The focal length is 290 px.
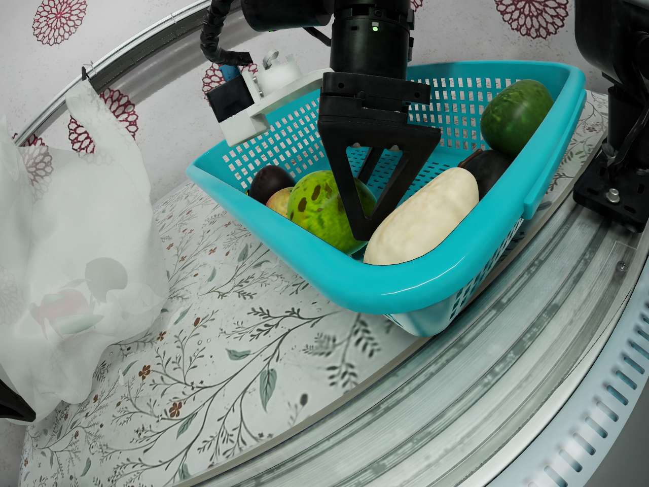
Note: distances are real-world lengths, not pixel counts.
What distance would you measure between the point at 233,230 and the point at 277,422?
0.28m

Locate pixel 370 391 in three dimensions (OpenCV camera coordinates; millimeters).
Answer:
(28, 89, 161)

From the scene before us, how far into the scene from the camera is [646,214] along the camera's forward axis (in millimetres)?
120

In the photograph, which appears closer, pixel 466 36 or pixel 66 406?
pixel 66 406

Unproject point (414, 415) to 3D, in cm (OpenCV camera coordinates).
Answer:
(5.0, 9.5, 13.8)

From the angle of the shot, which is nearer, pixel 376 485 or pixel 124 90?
pixel 376 485

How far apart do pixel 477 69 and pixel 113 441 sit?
49.7cm

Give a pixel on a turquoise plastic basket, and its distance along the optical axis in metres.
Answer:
(427, 296), 0.074 metres

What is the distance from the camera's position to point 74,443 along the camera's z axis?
195 mm

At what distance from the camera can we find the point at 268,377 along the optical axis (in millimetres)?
195

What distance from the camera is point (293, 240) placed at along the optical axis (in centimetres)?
11.2

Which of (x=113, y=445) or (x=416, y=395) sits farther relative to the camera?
(x=113, y=445)

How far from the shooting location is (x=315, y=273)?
0.311ft

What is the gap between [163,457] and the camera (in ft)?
0.54

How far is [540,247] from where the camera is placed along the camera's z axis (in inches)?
7.02

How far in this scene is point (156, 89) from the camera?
607 millimetres

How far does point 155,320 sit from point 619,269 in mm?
445

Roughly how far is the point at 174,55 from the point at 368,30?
695mm
